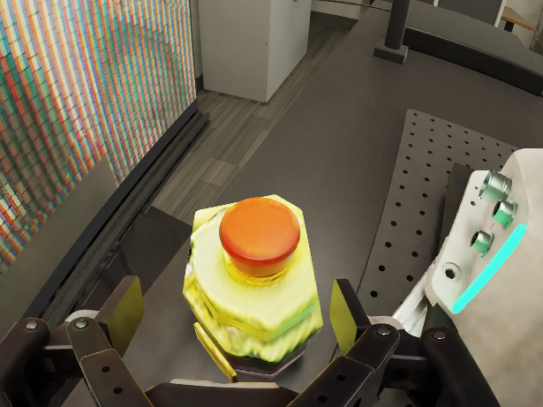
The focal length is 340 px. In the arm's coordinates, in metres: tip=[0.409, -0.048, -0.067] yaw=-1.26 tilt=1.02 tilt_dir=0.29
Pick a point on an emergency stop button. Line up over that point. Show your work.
Emergency stop button: pixel (265, 279)
Going straight down, the gripper lands at: (238, 297)
Error right in the image ≈ 0.014 m
Error up in the image ≈ 0.006 m
Image right, in the arm's axes = (cos(yaw), sin(yaw)) = (cos(-1.26), sin(-1.26)) = (0.306, -0.952)
Image up, in the arm's axes = (-sin(yaw), cos(yaw)) = (0.952, 0.306)
Move = error right · image right + error up · image up = 0.014 · (0.306, -0.952) + 0.006 · (0.952, 0.306) = (0.010, -0.011) m
Target = tip + move = (0.409, -0.048) + (0.010, -0.011) = (0.419, -0.059) m
Length of the move = √(0.010² + (-0.011)²) = 0.015 m
Lined up before moving (within 0.02 m)? 0.015 < 0.02, so yes
